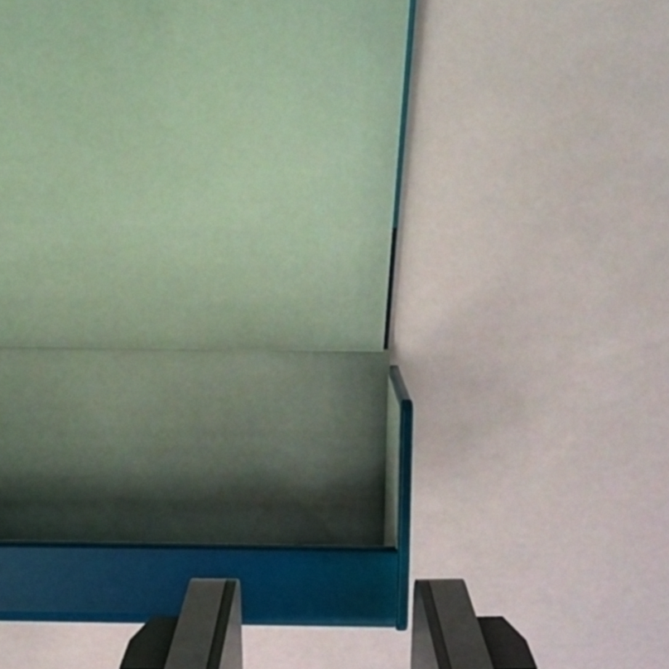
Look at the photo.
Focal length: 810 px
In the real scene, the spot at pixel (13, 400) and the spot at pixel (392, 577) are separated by ninety-two millimetres, point to point.
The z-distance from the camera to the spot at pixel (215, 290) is one hundred sixty-nine millimetres.
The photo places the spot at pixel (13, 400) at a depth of one hundred eighty-two millimetres.
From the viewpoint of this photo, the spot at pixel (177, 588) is one hundred fifty-seven millimetres away.
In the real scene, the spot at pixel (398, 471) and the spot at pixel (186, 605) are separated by fifty-seven millimetres, point to point.
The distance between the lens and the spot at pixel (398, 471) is one hundred fifty-six millimetres.
